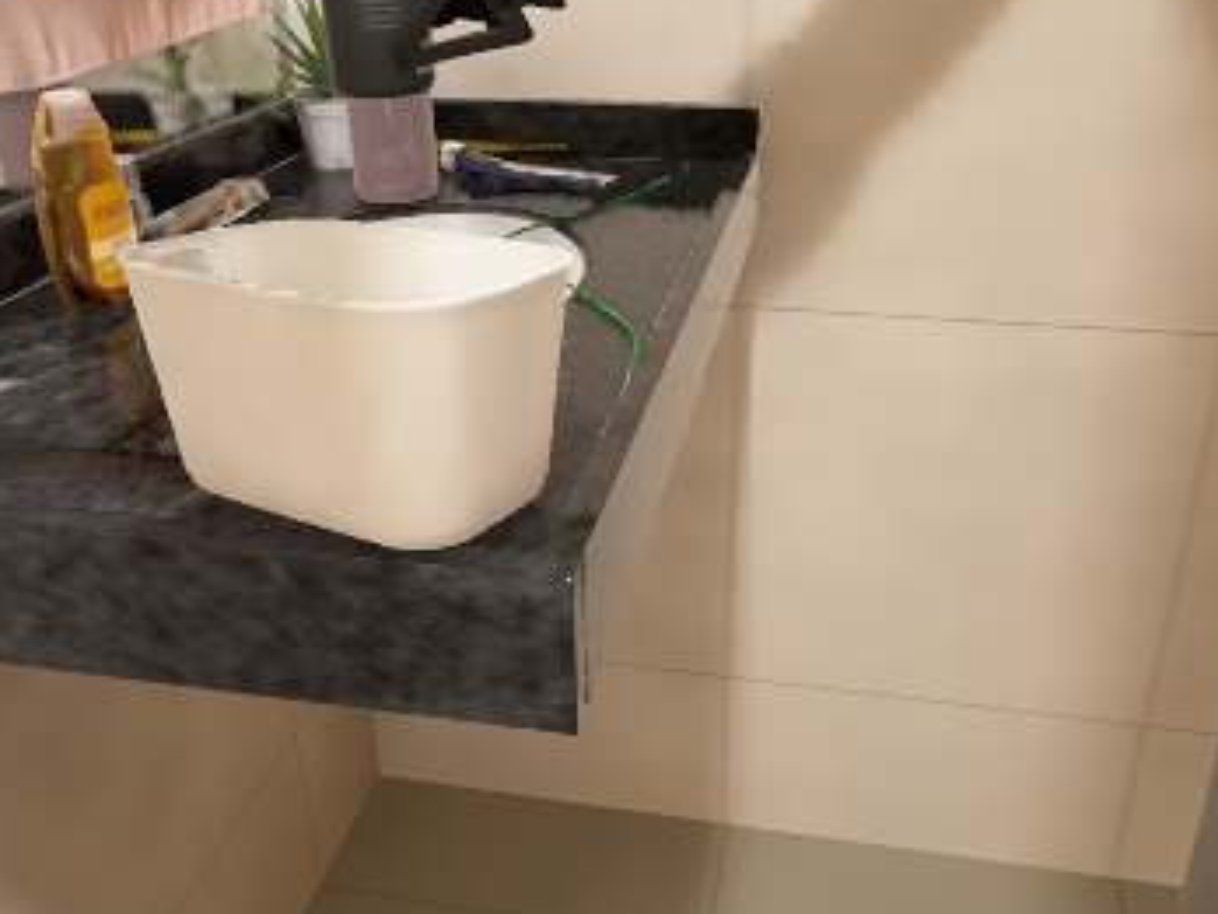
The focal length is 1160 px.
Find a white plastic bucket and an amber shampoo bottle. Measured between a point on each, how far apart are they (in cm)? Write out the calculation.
White plastic bucket: at (306, 316), depth ≈ 44.4 cm
Amber shampoo bottle: at (85, 166), depth ≈ 75.0 cm
Offset across the image ≈ 25.7 cm
Depth offset = 75.0 − 44.4 = 30.6 cm
Distance = √(offset across the image² + depth offset²) = √(25.7² + 30.6²) = 40.0 cm
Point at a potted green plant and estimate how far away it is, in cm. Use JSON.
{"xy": [327, 110], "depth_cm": 111.3}
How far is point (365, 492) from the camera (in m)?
0.470
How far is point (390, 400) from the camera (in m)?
0.447
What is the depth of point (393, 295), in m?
0.580
